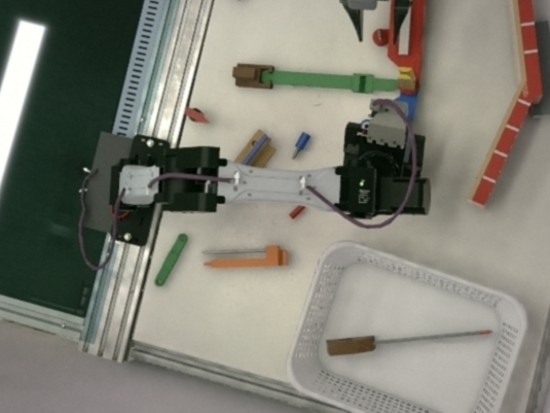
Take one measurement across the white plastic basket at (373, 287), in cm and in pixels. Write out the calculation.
True size ≈ 35.2 cm
Edges: (302, 309), (510, 379)
Size in pixels = sqrt((510 - 302)^2 + (379 - 309)^2) = 219 px
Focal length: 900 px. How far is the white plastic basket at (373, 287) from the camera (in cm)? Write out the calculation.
Distance = focal length * true size / size in pixels = 900 * 35.2 / 219 = 144.7 cm
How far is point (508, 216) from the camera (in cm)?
153.7
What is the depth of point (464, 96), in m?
1.564
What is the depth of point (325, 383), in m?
1.515
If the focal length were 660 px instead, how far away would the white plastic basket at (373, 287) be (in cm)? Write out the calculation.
Distance = focal length * true size / size in pixels = 660 * 35.2 / 219 = 106.1 cm
